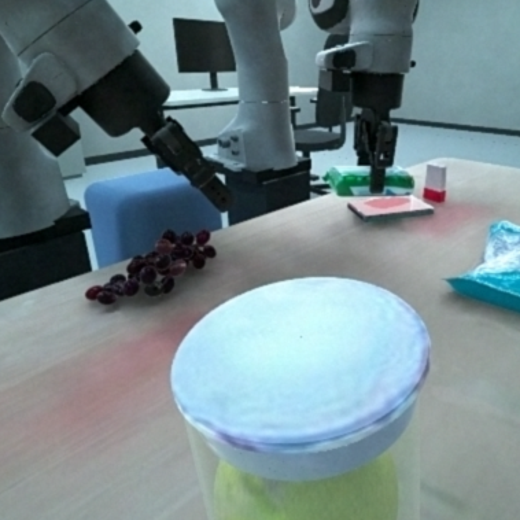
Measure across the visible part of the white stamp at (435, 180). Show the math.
Physical size ≈ 6.7 cm
Edges: (433, 201), (438, 164)
Size in the image = √((438 - 433)² + (201 - 164)²) = 37 px
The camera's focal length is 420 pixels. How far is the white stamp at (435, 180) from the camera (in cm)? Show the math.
Depth = focal length × physical size / size in the image = 420 × 6.7 / 37 = 76.1 cm
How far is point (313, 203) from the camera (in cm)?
75.8
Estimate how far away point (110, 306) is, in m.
0.440
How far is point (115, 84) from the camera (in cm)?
36.2
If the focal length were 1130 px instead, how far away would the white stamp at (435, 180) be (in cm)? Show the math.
Depth = focal length × physical size / size in the image = 1130 × 6.7 / 37 = 204.6 cm
